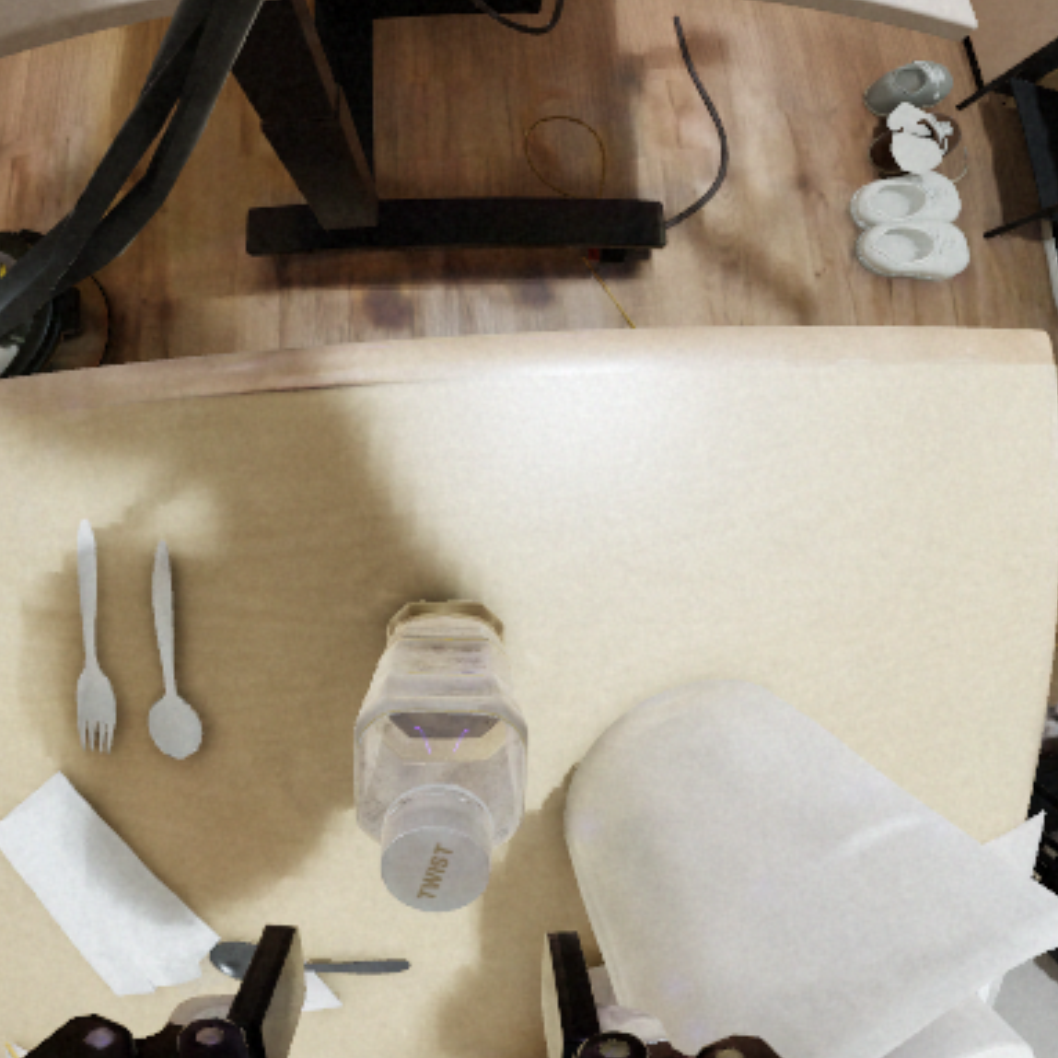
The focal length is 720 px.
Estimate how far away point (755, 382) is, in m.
0.384
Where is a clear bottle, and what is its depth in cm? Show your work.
Position in the image: (421, 705)
Edge pixels: (353, 726), (527, 726)
Span in pixels = 527 - 353 = 174 px
Actual span: about 5.7 cm
Depth = focal length * actual span / span in pixels = 720 * 5.7 / 174 = 23.6 cm
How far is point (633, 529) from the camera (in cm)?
38.4
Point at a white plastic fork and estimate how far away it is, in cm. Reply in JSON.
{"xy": [92, 708], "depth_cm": 38.1}
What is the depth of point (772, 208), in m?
1.141
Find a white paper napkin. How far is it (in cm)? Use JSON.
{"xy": [62, 849], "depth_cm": 38.3}
